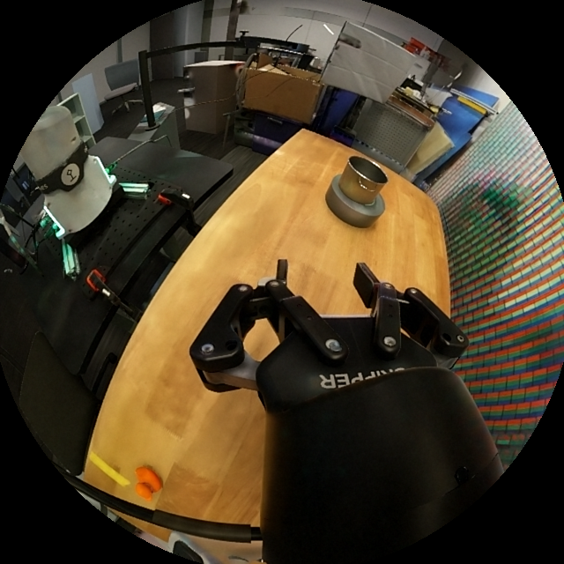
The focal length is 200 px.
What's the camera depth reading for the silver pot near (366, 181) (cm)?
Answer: Depth: 33.1 cm.
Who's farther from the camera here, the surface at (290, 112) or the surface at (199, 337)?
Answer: Farther: the surface at (290, 112)
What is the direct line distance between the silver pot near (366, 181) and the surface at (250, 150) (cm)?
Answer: Just about 176.4 cm.
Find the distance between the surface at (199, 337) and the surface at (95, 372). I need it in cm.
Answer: I get 129.9 cm.
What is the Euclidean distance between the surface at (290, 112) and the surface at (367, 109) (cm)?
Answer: About 62.5 cm.
